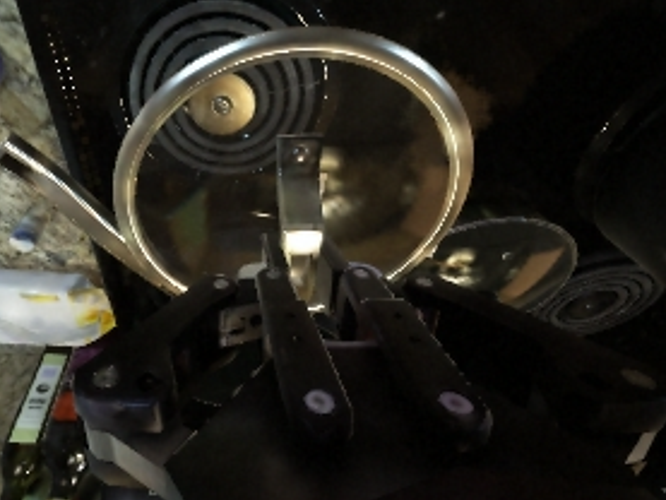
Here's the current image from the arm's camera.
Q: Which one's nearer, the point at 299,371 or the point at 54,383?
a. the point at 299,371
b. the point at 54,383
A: a
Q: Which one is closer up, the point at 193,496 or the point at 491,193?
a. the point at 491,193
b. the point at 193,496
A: b
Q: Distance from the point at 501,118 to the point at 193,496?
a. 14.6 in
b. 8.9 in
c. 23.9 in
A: a
